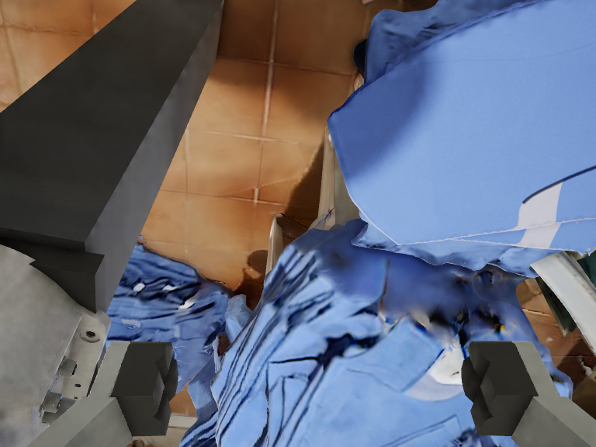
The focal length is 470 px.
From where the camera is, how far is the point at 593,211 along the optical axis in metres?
0.653

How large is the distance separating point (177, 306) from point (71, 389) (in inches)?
39.11

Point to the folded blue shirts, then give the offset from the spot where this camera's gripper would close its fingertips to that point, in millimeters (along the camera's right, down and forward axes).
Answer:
(402, 57), offset (112, -223, 402)

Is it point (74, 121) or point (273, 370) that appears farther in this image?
point (273, 370)

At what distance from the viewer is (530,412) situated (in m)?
0.107

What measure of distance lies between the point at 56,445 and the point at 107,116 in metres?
0.480

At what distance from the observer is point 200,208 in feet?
4.537

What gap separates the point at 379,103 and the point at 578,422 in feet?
1.630

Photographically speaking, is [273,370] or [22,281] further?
[273,370]

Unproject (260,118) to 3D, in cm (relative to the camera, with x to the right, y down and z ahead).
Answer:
(-9.8, -27.3, 120.6)

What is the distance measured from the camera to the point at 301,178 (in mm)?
1317

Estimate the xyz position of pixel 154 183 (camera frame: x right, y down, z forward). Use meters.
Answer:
(-0.190, -0.053, 0.617)

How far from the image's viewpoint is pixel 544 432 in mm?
105

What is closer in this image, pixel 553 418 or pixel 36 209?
pixel 553 418

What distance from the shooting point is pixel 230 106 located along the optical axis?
1.187 meters

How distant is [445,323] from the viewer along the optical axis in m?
0.682

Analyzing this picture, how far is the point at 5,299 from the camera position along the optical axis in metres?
0.324

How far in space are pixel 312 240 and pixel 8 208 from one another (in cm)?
50.5
